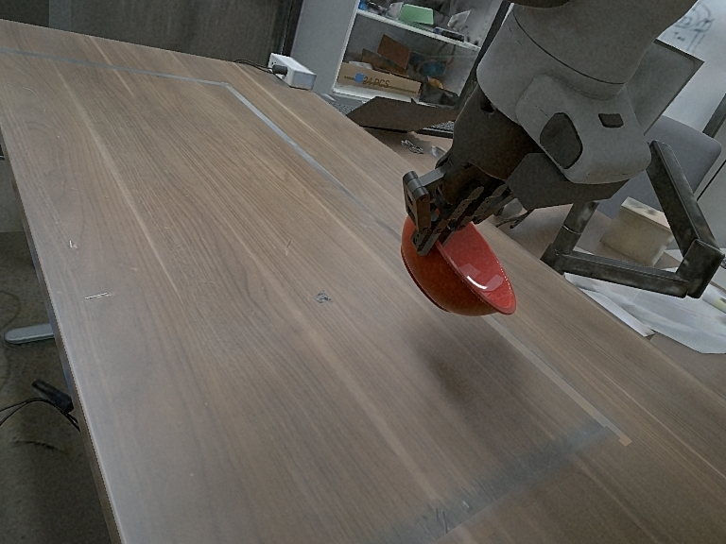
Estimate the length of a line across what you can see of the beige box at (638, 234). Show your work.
Physical size ≈ 9.5 cm
Edge pixels: (628, 255), (646, 220)
Size in the image = √((646 − 628)² + (255 − 220)²) = 39 px
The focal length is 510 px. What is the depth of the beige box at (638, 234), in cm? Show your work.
Depth = focal length × physical size ÷ size in the image = 510 × 9.5 ÷ 39 = 124.2 cm
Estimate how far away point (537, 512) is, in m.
0.427
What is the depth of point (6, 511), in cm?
109.3
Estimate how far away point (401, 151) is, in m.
1.370
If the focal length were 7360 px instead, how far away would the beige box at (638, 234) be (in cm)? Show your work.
Depth = focal length × physical size ÷ size in the image = 7360 × 9.5 ÷ 39 = 1792.8 cm
